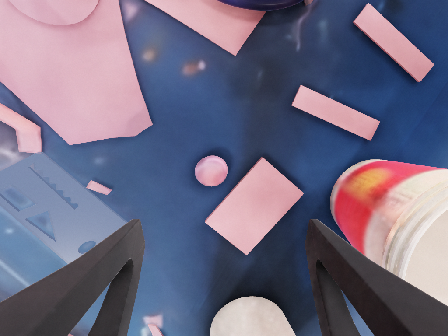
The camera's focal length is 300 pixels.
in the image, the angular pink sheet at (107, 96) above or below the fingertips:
above
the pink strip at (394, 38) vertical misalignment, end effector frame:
up by 55 mm
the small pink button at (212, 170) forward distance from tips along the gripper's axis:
61 mm
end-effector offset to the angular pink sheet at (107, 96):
left by 67 mm, up by 28 mm, forward by 77 mm
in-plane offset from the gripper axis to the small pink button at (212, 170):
left by 8 mm, down by 11 mm
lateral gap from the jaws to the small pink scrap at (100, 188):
left by 75 mm
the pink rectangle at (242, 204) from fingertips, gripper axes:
right by 10 mm, down by 34 mm, forward by 59 mm
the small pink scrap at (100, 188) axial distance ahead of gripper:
58 mm
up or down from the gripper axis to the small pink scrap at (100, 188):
down
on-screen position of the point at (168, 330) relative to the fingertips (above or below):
below
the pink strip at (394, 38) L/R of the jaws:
right
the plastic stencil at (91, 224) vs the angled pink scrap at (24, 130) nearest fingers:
the plastic stencil
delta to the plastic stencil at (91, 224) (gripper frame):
left by 82 mm, down by 43 mm, forward by 49 mm
